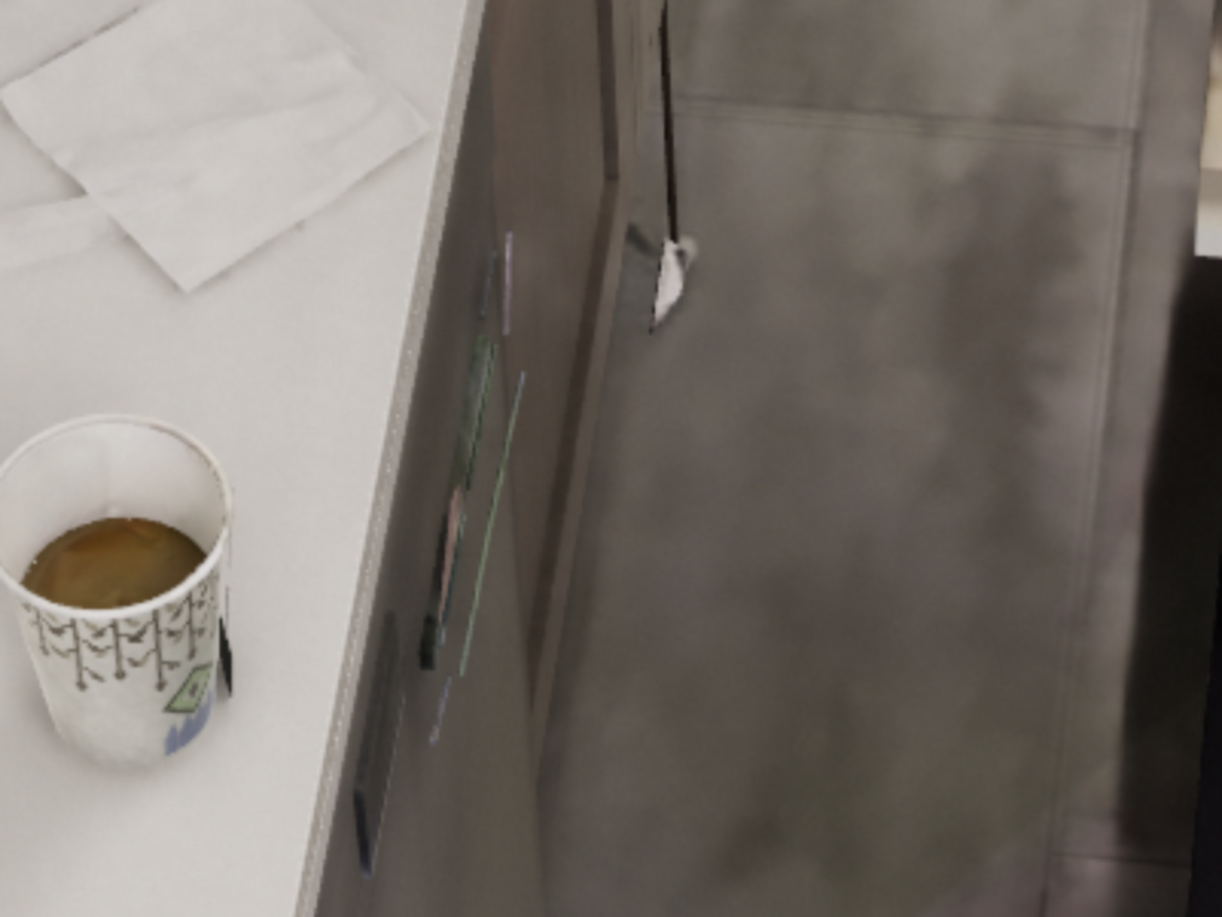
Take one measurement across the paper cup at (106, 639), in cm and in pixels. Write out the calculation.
Actual size ~ 13.2 cm
Edges: (106, 414), (106, 764)
Size in pixels = 764 - 414 = 350 px
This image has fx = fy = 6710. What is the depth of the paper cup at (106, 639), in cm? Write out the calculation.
Distance = focal length * actual size / size in pixels = 6710 * 13.2 / 350 = 253.1 cm
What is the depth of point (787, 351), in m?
3.63
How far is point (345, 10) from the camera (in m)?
2.66
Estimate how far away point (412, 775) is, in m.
2.72
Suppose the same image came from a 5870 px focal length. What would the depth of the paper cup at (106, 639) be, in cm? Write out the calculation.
Distance = focal length * actual size / size in pixels = 5870 * 13.2 / 350 = 221.4 cm
